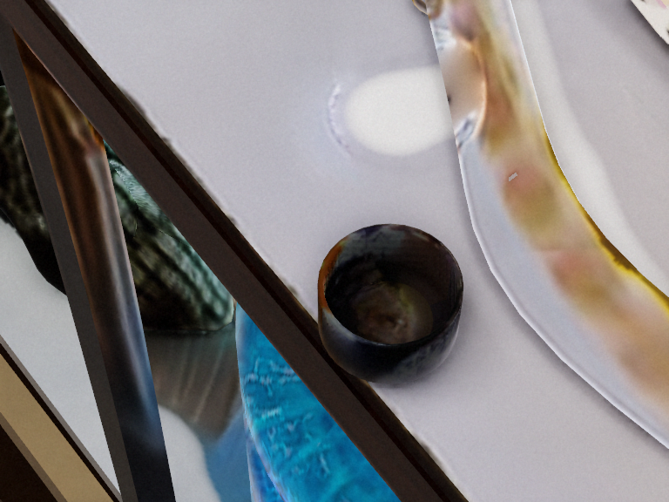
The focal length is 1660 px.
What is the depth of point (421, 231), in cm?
36.6
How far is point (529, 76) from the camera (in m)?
0.387
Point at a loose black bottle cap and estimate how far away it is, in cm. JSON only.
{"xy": [406, 312], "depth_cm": 37.2}
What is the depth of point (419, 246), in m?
0.369
